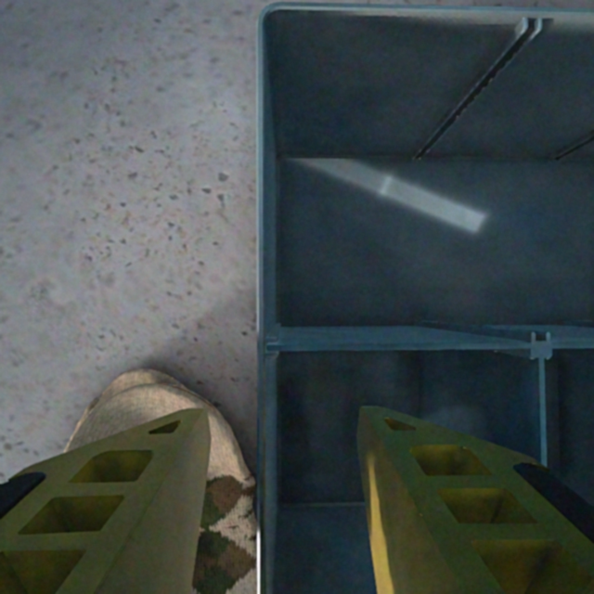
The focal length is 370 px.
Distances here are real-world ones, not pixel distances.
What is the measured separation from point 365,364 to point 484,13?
4.70 inches

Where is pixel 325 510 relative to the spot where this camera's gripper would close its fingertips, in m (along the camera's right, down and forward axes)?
(0.015, 0.056, 0.059)

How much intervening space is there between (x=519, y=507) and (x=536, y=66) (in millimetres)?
112

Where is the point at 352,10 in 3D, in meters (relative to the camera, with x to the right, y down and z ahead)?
(0.012, -0.064, 0.084)

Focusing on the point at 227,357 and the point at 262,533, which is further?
the point at 227,357

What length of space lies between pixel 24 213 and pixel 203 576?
165 mm

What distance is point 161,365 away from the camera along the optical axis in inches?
6.25

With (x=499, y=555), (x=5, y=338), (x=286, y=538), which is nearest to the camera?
(x=499, y=555)

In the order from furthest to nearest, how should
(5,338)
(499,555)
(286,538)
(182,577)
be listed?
(5,338), (286,538), (182,577), (499,555)

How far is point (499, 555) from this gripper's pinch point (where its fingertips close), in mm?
55

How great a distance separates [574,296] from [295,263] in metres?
0.12

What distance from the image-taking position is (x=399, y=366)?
6.27 inches

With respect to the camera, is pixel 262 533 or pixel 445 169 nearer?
pixel 262 533

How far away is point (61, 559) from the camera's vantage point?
4.7cm

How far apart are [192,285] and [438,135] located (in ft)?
0.37

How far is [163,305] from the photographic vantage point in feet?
0.52

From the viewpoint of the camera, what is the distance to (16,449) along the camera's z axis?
15.6cm

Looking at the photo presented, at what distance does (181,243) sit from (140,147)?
4.5 centimetres

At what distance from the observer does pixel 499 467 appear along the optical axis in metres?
0.06

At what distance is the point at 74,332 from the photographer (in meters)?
0.16

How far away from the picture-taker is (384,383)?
159 millimetres

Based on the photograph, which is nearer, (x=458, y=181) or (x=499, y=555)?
(x=499, y=555)

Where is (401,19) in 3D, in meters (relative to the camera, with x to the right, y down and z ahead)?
(0.024, -0.064, 0.087)

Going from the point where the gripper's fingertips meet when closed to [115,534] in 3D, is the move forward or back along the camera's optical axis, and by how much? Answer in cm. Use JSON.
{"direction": "back", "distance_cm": 4.6}

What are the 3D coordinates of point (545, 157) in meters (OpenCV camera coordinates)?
(0.109, -0.061, 0.164)

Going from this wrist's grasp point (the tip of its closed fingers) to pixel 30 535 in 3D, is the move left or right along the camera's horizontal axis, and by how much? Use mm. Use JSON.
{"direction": "left", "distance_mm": 31}

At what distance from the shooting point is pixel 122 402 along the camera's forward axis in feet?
0.46
